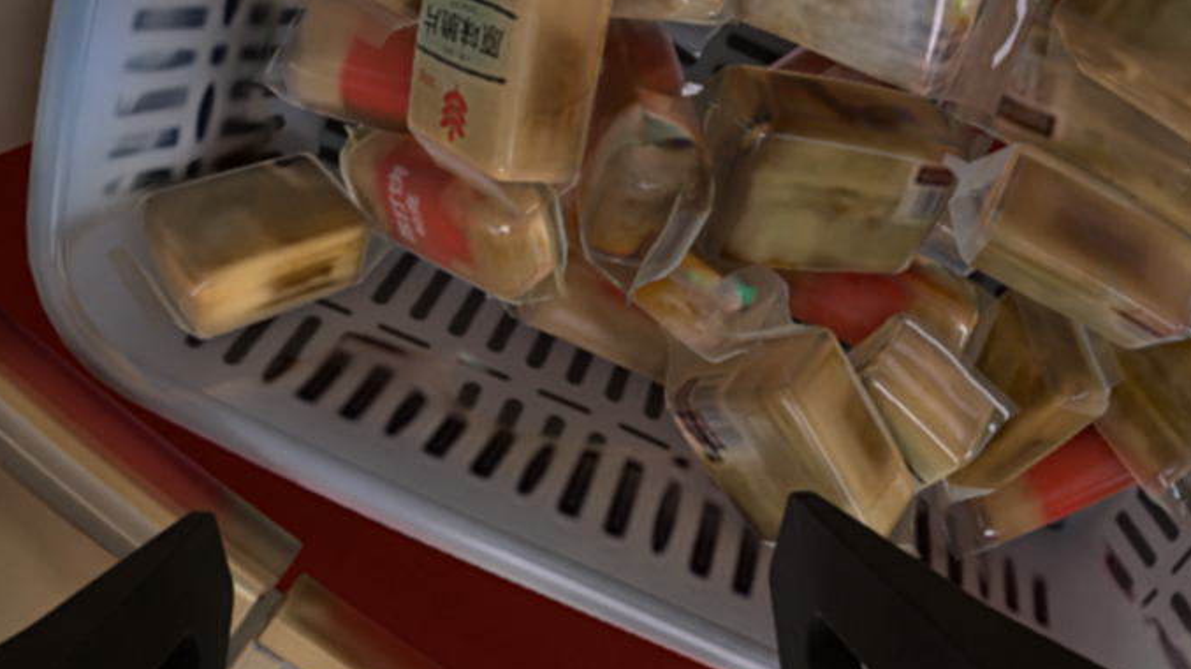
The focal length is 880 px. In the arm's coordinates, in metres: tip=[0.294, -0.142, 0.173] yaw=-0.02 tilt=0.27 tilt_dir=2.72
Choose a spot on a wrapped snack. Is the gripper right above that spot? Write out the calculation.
Wrapped snack: at (927, 2)
Going straight down, the gripper lands at: (629, 232)
Offset right in the image ≈ 0.071 m
Offset up in the image ≈ 0.065 m
Image right, in the arm's axes = (cos(yaw), sin(yaw)) = (cos(-0.02), sin(-0.02)) = (1.000, -0.020)
Image up, in the arm's axes = (-sin(yaw), cos(yaw)) = (0.020, 1.000)
Move = offset right × image right + offset up × image up = 0.071 × (1.000, -0.020) + 0.065 × (0.020, 1.000) = (0.072, 0.064) m
New position = tip + move = (0.294, -0.142) + (0.072, 0.064) = (0.366, -0.078) m
Distance to move = √(0.072² + 0.064²) = 0.096 m
Lined up (within 0.02 m)? 0.096 ≥ 0.02, so no
